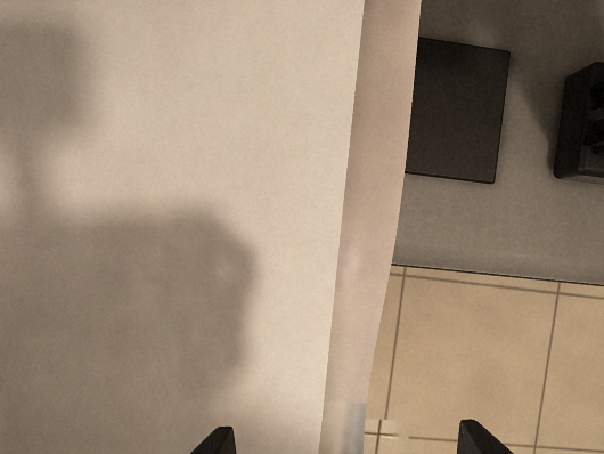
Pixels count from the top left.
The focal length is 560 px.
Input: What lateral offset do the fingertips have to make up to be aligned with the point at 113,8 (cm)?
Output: left 9.2 centimeters
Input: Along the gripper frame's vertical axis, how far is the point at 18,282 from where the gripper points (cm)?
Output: down 2.7 centimeters
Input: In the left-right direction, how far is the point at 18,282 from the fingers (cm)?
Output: left 13.5 centimeters
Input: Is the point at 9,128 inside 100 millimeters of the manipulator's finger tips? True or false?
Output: false
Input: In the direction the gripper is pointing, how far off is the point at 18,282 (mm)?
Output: 127 millimeters
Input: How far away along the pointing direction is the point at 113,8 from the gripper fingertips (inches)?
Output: 6.8 inches
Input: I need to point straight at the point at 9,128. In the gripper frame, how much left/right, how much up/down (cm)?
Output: left 13.5 centimeters and up 3.2 centimeters
